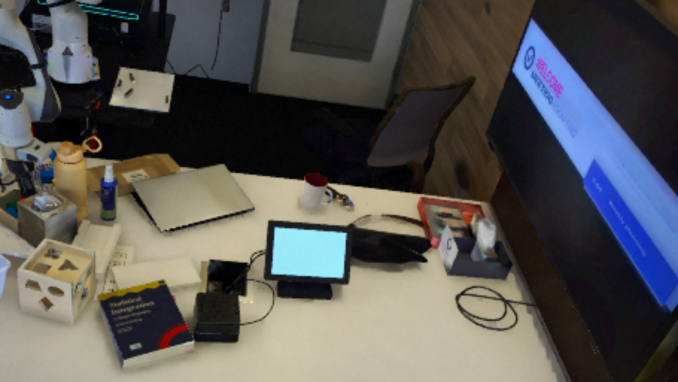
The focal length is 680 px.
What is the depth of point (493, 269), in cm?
230.6
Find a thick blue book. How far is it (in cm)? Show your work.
Location: (134, 311)
Endpoints: (108, 333), (181, 315)
Apparent span = sqrt((181 - 108)^2 + (333 - 315)^2) = 75 px
Real span: about 18.6 cm
Distance = focal length * real span / apparent span = 680 * 18.6 / 75 = 168.6 cm
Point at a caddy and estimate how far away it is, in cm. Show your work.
Location: (455, 251)
Endpoints: (438, 246), (509, 270)
Apparent span = sqrt((509 - 438)^2 + (270 - 246)^2) = 75 px
Real span: about 25.2 cm
Distance = focal length * real span / apparent span = 680 * 25.2 / 75 = 228.5 cm
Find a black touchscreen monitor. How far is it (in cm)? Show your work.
Location: (297, 255)
Endpoints: (265, 258), (349, 264)
Apparent span = sqrt((349 - 265)^2 + (264 - 258)^2) = 84 px
Real span: about 25.4 cm
Distance = focal length * real span / apparent span = 680 * 25.4 / 84 = 205.6 cm
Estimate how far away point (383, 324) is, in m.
2.040
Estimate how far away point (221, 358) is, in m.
1.799
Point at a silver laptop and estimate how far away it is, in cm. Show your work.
Location: (192, 191)
Endpoints: (141, 209), (238, 185)
Apparent span = sqrt((238 - 141)^2 + (209 - 185)^2) = 100 px
Real span: about 33.8 cm
Distance = focal length * real span / apparent span = 680 * 33.8 / 100 = 229.8 cm
